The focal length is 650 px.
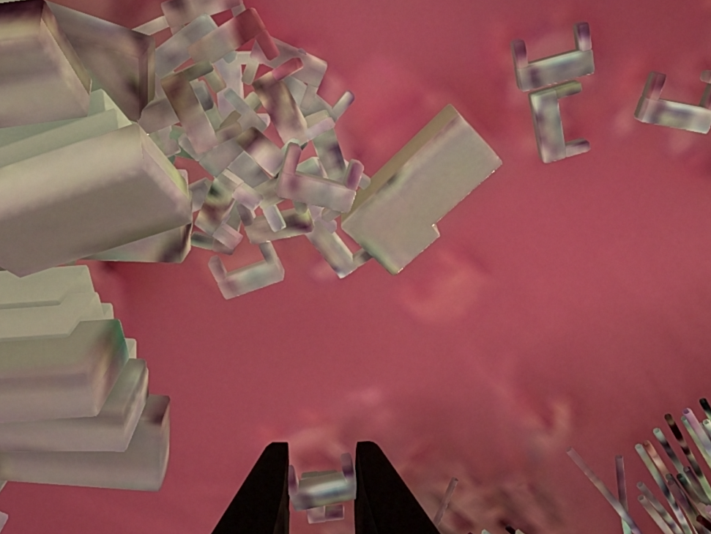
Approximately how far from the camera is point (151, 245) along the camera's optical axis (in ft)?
0.278

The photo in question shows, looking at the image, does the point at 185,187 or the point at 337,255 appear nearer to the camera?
the point at 185,187

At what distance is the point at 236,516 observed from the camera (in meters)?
0.078

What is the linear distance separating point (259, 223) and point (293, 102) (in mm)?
21

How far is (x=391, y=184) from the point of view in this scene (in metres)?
0.097

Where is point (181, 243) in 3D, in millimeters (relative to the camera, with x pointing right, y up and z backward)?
(-23, 3, -85)

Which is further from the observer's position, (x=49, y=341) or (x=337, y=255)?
(x=337, y=255)

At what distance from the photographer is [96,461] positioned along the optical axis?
82 millimetres

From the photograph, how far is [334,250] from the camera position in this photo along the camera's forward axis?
0.109 meters

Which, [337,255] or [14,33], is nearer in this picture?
[14,33]

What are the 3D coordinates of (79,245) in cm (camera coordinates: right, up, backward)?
(-2.9, 0.2, -6.8)

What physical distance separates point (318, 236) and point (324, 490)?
0.134 ft

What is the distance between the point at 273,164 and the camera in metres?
0.093

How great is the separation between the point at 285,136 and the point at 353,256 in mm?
26

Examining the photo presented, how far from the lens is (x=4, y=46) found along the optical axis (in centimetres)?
6.1

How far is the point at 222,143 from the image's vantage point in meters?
0.094

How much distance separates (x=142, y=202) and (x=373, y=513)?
1.79 inches
